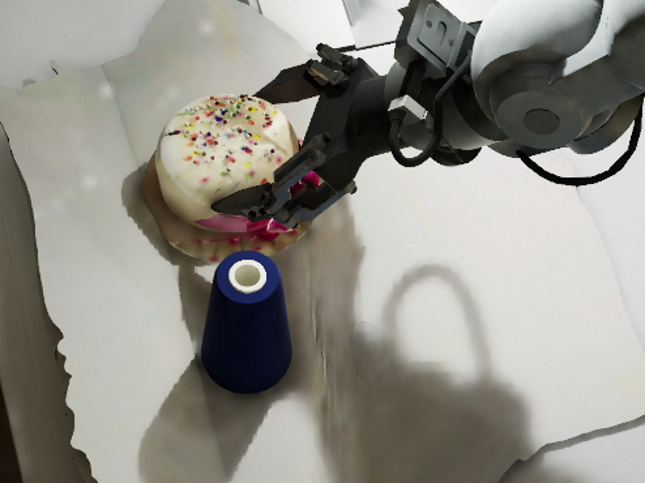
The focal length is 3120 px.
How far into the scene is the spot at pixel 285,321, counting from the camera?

The depth of the spot at pixel 285,321 is 2.03 meters.

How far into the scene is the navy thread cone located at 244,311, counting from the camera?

The depth of the navy thread cone located at 244,311 is 1.98 meters.

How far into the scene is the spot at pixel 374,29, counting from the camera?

The depth of the spot at pixel 374,29 is 2.26 meters.

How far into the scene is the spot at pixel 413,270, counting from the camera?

The depth of the spot at pixel 413,270 is 2.14 meters.

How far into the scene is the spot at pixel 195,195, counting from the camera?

The depth of the spot at pixel 195,195 is 2.09 meters.

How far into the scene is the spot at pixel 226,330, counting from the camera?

The depth of the spot at pixel 226,330 is 2.01 meters.

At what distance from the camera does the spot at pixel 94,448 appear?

Relative to the camera, the spot at pixel 94,448 sits at a depth of 2.01 meters.

